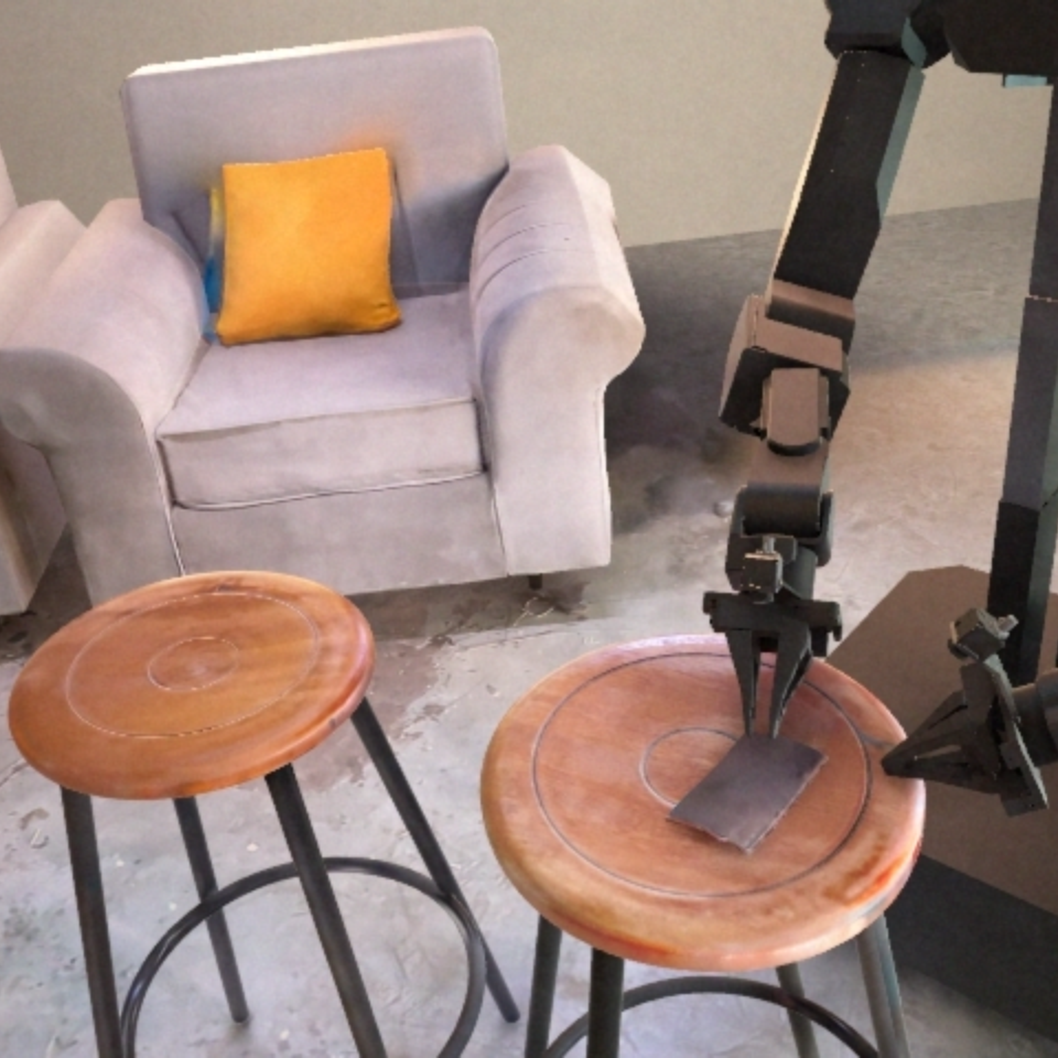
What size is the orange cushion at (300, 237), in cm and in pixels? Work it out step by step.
Actual size ~ 35.4 cm
Edge pixels: (292, 161), (311, 335)
Size in pixels = sqrt((311 - 292)**2 + (335 - 161)**2) = 175 px
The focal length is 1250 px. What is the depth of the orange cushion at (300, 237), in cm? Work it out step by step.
Distance = focal length * actual size / size in pixels = 1250 * 35.4 / 175 = 252.9 cm
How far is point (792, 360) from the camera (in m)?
1.128
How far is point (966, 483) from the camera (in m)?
2.689
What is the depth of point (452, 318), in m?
2.523
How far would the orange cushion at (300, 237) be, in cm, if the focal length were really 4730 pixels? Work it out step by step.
Distance = focal length * actual size / size in pixels = 4730 * 35.4 / 175 = 956.8 cm
